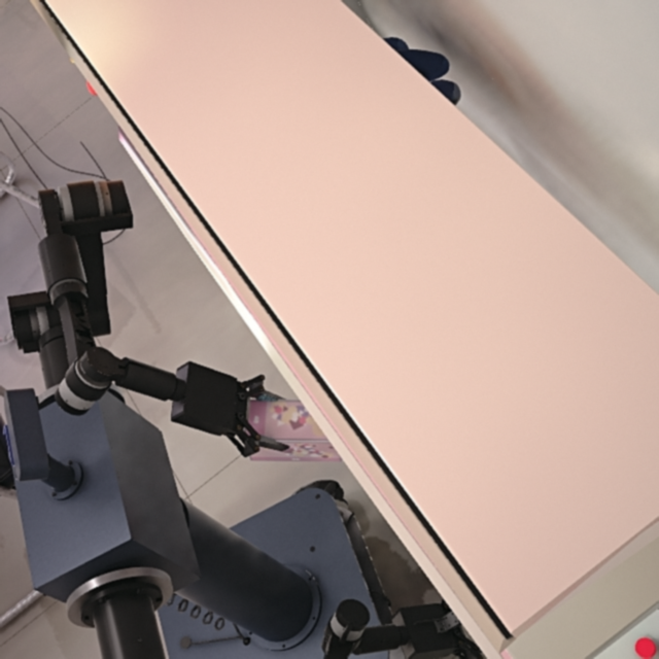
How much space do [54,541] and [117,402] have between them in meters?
0.277

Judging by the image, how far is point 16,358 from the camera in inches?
136.63

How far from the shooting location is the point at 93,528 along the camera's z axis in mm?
1694

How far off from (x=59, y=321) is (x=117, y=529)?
1.626 feet

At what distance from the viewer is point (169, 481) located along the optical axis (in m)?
1.924

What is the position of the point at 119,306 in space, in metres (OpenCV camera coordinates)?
(-0.651, -0.072, 3.403)

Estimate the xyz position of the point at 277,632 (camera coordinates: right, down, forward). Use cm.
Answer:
(-11.1, 64.6, 233.4)

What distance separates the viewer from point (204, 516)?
2.033 metres

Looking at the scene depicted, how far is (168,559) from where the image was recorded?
1.750 m

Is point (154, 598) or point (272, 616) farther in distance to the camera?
point (272, 616)

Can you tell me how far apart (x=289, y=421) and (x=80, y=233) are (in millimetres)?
489

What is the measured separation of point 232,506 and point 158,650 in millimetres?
1265

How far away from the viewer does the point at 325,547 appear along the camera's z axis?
2.464 meters

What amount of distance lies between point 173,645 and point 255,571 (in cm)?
46.2

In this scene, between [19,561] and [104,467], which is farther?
[19,561]

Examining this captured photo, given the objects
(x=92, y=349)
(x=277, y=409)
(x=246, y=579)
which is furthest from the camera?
(x=246, y=579)

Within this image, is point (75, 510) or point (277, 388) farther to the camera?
point (277, 388)

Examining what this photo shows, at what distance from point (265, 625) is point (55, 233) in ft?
3.121

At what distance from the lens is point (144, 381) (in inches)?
66.37

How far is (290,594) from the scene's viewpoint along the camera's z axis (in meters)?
2.304

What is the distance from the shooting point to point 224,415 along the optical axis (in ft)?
5.768

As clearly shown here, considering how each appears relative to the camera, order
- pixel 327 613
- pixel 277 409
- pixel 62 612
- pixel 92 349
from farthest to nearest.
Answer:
pixel 62 612 → pixel 327 613 → pixel 277 409 → pixel 92 349

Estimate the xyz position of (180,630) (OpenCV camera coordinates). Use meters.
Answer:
(-0.341, 0.690, 2.510)
